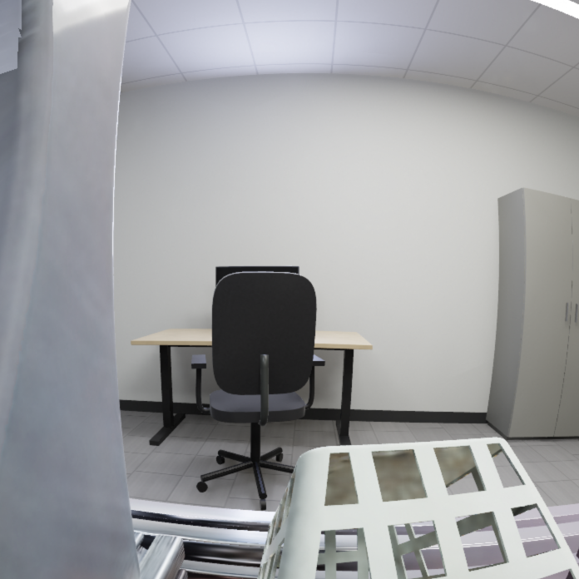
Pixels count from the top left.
(1) The spot at pixel (121, 488) nearer to the lens than the spot at pixel (549, 565)? Reply YES or NO.
Solution: NO
(2) I want to know how far the spot at pixel (23, 477) is from the camera. Use centimetres. Tell me briefly.
Solution: Approximately 7.7 cm.
(3) Which of the white basket seen at (414, 479) and the spot at pixel (281, 342) is at the greater distance from the camera? Tell me briefly.
Solution: The spot at pixel (281, 342), I'd say.
(4) camera to the spot at pixel (242, 413) longer than camera to the spot at pixel (109, 81)? Reply YES or NO.
Solution: YES
(5) How far apart are the spot at pixel (23, 477) and the white basket seen at (414, 479) in real space, point to point (centimetres)? Tell me briefly.
Solution: About 11.5 cm.
(6) What depth would a depth sensor at the camera report for the spot at pixel (115, 117) (centimetres)? Tell me briefly.
Solution: Estimated at 13.7 cm.
